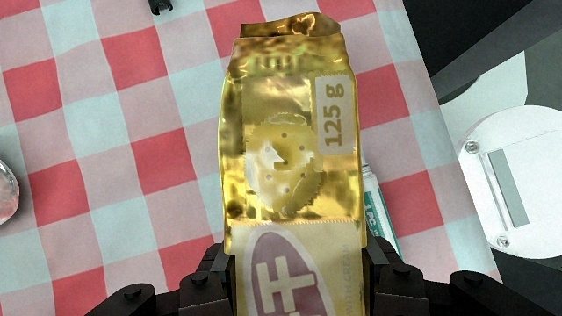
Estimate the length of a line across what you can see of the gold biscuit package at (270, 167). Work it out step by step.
True size ~ 5.1 cm
Edge pixels: (219, 171), (361, 162)
Size in pixels = sqrt((361 - 219)**2 + (171 - 162)**2) = 142 px
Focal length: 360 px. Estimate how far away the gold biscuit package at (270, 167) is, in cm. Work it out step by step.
Distance = focal length * true size / size in pixels = 360 * 5.1 / 142 = 12.9 cm
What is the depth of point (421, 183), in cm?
25.9
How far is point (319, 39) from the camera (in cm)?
14.4
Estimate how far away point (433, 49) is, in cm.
54.1
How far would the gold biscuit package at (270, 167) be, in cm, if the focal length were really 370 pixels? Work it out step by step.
Distance = focal length * true size / size in pixels = 370 * 5.1 / 142 = 13.3 cm
